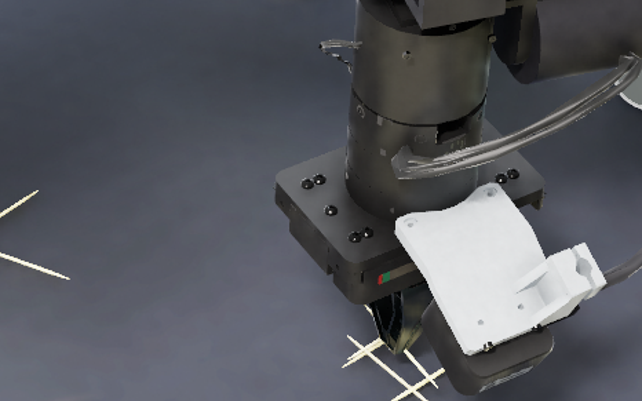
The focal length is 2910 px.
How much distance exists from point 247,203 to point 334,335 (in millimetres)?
99

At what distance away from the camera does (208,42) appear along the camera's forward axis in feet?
4.934

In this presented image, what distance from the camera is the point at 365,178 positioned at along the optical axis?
4.018 feet

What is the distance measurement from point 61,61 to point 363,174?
31.1cm

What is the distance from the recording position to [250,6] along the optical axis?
5.007 ft

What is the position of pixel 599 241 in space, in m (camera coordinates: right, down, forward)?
(0.134, 0.020, 1.398)

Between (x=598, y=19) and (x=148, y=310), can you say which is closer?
(x=598, y=19)

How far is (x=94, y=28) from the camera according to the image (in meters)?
1.510

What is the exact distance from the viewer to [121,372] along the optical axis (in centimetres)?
132.8

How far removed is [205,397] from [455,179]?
175mm

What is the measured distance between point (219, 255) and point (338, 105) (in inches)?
4.91

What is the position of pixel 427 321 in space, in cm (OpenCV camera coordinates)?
(4.5, 5.1, 121.3)

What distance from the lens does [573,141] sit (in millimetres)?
1452

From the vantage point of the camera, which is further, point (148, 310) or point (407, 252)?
point (148, 310)

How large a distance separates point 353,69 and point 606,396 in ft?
0.719

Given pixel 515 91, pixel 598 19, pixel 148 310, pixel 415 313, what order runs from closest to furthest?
pixel 598 19
pixel 415 313
pixel 148 310
pixel 515 91

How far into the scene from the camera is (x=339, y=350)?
1341 millimetres

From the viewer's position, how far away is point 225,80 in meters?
1.481

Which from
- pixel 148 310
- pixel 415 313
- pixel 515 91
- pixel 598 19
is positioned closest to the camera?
pixel 598 19

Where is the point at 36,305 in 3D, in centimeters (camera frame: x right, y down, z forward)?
(-13.3, 4.9, 135.9)

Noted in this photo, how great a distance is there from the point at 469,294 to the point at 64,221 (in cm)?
27.6

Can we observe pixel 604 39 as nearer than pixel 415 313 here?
Yes

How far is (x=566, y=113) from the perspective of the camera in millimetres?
1182
